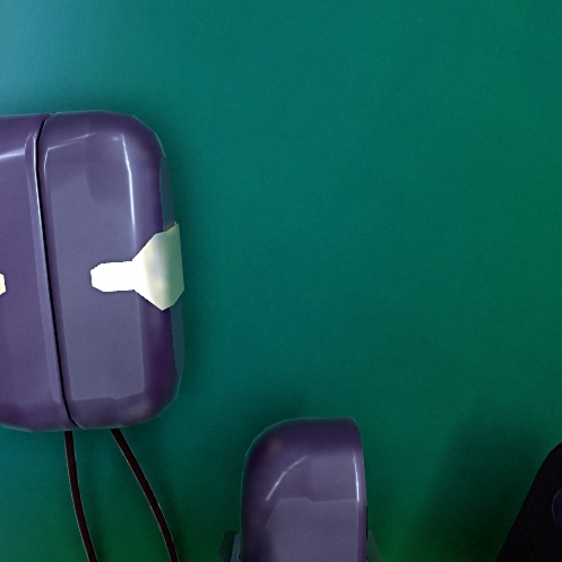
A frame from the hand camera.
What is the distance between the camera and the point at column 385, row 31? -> The point at column 385, row 31 sits about 7.1 in away.
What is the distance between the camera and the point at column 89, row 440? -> The point at column 89, row 440 sits about 8.4 in away.
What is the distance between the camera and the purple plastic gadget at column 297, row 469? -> The purple plastic gadget at column 297, row 469 sits about 5.7 in away.
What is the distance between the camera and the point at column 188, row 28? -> The point at column 188, row 28 sits about 7.1 in away.
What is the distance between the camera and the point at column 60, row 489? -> The point at column 60, row 489 sits about 8.6 in away.
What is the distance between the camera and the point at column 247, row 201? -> The point at column 247, row 201 sits about 7.6 in away.
